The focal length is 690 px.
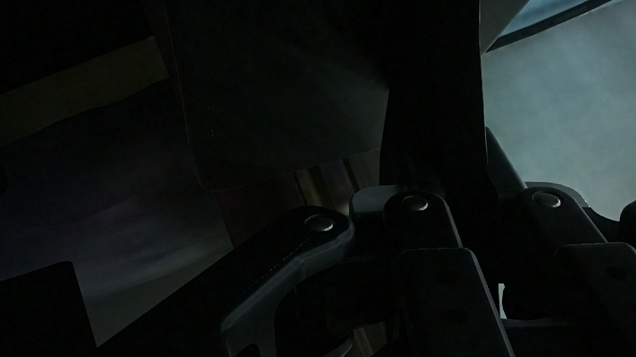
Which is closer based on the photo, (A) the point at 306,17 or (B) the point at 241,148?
(A) the point at 306,17

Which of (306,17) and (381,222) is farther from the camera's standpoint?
(306,17)

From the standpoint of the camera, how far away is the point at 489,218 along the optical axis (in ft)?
0.475

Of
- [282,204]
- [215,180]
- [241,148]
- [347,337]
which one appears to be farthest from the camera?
[282,204]

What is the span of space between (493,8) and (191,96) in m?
0.089

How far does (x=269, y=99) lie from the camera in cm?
21.2

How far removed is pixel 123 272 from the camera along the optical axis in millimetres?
1970

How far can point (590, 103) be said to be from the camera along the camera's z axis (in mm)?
385

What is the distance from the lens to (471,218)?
0.478 ft

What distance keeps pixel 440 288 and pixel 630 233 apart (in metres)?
0.047

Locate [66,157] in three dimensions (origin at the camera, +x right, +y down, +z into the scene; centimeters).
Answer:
(-49.5, -4.2, 137.2)

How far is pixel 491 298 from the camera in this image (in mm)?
96

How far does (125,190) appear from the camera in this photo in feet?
4.418

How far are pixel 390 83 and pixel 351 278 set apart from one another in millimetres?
121

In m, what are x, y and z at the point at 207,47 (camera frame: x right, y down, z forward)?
(-0.026, -0.031, 0.166)

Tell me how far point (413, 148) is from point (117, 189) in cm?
125.9

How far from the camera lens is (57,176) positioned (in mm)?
1370

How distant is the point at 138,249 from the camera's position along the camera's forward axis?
1.717 m

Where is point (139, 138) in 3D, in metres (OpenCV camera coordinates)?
(-0.348, -0.077, 1.362)

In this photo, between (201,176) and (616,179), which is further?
(616,179)

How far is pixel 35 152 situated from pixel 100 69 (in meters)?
0.210

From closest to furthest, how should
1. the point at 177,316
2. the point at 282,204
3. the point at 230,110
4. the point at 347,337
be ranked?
1. the point at 177,316
2. the point at 347,337
3. the point at 230,110
4. the point at 282,204

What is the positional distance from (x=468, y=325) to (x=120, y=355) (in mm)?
46
